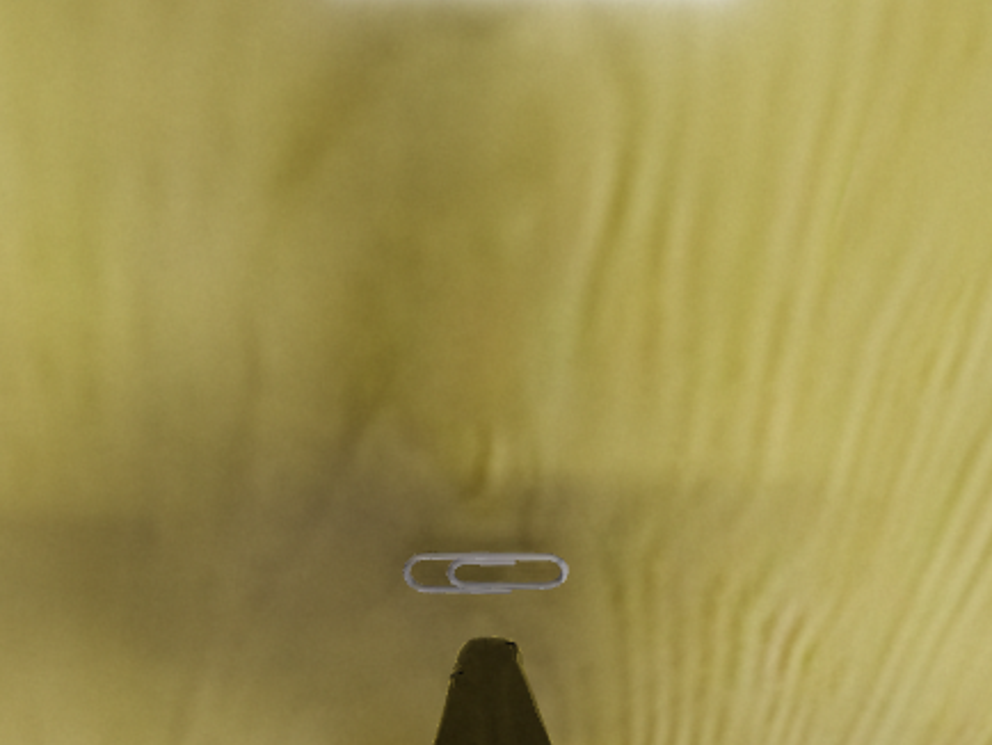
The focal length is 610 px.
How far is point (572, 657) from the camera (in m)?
0.12
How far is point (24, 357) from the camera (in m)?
0.09
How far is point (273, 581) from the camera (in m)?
0.11
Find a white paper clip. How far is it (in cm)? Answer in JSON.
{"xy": [458, 586], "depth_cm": 10.7}
